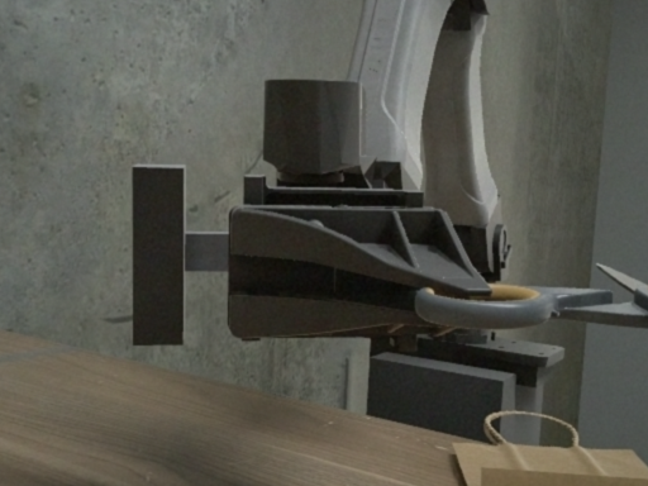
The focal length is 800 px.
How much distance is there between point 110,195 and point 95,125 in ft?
0.312

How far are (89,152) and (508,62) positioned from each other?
145.4cm

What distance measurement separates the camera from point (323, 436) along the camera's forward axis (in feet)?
1.780

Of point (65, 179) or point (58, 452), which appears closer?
point (58, 452)

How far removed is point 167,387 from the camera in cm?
64.5

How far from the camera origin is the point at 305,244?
1.175 feet

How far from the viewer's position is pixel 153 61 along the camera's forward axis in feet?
3.679

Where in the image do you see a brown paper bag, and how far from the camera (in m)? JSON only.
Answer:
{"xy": [567, 485], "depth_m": 0.401}

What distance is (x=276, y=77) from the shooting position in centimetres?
135.4

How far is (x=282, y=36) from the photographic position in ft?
4.454

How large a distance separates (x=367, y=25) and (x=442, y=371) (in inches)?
13.96

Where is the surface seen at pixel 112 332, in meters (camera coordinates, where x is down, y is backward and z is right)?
(0.122, -1.103, -0.290)

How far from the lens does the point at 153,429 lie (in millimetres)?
535

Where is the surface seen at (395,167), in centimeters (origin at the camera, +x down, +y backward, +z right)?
(-4.9, -52.5, 4.7)

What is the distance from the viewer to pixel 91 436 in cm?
51.5

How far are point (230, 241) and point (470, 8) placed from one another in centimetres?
36.8

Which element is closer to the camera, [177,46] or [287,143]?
[287,143]
